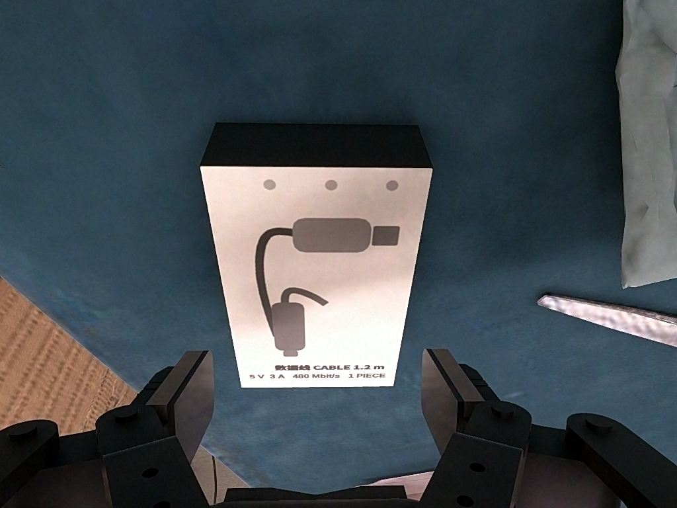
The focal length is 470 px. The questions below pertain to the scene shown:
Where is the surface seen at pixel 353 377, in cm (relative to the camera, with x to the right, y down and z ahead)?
(0.6, 5.3, 20.2)

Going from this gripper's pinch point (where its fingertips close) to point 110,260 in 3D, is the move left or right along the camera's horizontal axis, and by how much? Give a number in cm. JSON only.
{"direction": "left", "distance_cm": 8.7}

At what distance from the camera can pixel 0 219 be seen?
0.580 feet

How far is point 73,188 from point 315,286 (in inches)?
3.70

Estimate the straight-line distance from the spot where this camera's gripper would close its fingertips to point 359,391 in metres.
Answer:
0.12

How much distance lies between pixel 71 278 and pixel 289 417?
142mm

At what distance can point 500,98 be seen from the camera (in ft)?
0.50

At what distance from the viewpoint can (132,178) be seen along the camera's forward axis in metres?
0.17

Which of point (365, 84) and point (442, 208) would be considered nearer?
point (365, 84)

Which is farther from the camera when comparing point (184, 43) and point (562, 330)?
point (562, 330)

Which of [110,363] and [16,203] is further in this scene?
[110,363]

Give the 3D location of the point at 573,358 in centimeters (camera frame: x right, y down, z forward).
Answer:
(12.3, 5.5, 24.5)

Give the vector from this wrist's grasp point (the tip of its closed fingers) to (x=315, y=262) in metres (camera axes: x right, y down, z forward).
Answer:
(-0.002, -0.037, 0.009)

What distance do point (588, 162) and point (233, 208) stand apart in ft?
0.41

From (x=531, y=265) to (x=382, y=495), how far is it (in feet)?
0.48

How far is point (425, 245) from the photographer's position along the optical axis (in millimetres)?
191

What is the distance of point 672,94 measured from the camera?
0.452 ft

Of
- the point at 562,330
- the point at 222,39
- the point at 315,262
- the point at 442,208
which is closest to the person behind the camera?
the point at 222,39

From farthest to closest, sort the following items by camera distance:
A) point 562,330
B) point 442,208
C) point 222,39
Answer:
point 562,330 > point 442,208 > point 222,39

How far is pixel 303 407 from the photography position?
26.8 cm

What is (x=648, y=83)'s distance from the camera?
0.434ft

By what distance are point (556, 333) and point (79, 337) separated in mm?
230

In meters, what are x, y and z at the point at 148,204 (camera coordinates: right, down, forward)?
(-0.071, -0.018, 0.174)

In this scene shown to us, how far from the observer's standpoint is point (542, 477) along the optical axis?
0.322ft

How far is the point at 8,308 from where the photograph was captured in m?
0.84

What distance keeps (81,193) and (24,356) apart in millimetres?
861

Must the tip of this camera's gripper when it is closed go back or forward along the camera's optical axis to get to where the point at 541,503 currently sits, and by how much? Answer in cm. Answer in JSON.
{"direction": "back", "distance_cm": 4.9}
